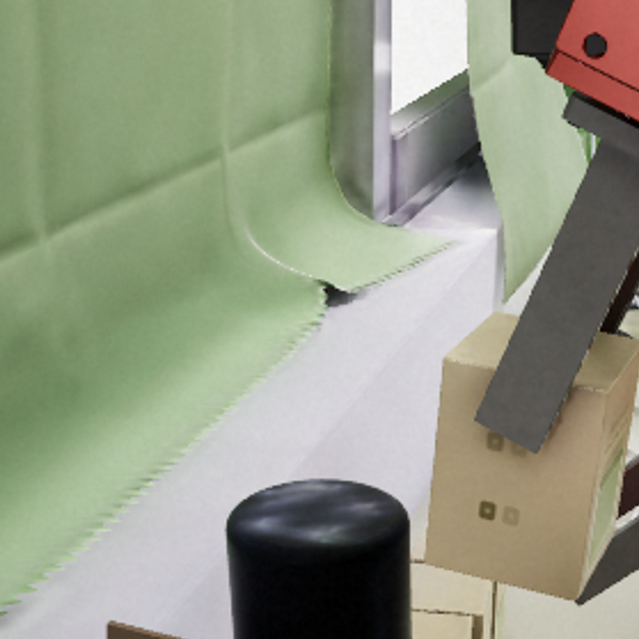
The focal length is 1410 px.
Question: Compare the depth of the point at (330, 548) and the point at (156, 234). Which is farther?
Answer: The point at (156, 234).

Question: What's the range from the camera to the point at (37, 136)?
Answer: 69.2 centimetres.

Question: Of the two, the point at (498, 294) and the point at (292, 292), which is closest to the camera?
Answer: The point at (292, 292).

Question: Length of the straight line joining the point at (573, 273) and the point at (292, 292)?
Answer: 55.3 centimetres.

Question: How far back from the lens is the point at (610, 326)?
Answer: 43.2 centimetres.

Question: What's the distance between the point at (156, 234) and the point at (330, 548)?
Answer: 43.9 centimetres.

Question: Tell me the distance between the camera and the point at (573, 273).
Answer: 37.2 centimetres.

